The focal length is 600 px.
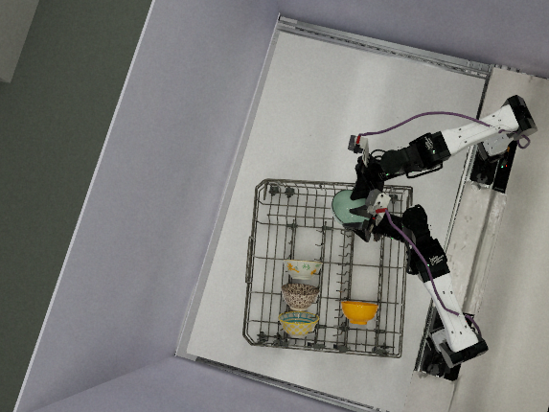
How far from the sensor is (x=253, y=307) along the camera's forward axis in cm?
190.5

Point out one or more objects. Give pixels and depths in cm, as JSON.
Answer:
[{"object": "brown patterned bowl", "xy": [290, 294], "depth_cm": 175.3}, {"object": "white bowl", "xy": [308, 268], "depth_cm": 176.6}, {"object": "orange yellow bowl", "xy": [354, 314], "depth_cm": 173.0}, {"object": "yellow patterned bowl", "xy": [294, 328], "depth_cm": 174.2}, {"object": "grey metal dish rack", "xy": [289, 191], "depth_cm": 190.1}]

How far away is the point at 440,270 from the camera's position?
4.390 feet

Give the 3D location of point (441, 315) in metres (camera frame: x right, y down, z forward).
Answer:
(0.384, 0.253, 1.357)

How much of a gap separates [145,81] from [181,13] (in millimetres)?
183

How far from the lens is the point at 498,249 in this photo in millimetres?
1833

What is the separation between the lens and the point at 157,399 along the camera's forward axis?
4.514ft

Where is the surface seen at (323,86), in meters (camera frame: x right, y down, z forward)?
(0.163, -0.397, 1.986)

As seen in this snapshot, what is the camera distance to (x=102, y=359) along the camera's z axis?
1.335 metres

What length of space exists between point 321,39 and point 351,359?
1.062m

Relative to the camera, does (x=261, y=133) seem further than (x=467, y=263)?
Yes

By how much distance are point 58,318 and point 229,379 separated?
81.6 cm

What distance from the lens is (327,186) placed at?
1.935 m

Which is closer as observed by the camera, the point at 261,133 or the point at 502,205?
the point at 502,205

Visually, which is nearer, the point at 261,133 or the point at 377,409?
the point at 377,409

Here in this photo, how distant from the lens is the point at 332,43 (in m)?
2.024

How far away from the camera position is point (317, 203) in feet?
6.333

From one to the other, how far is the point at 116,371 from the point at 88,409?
0.274 meters
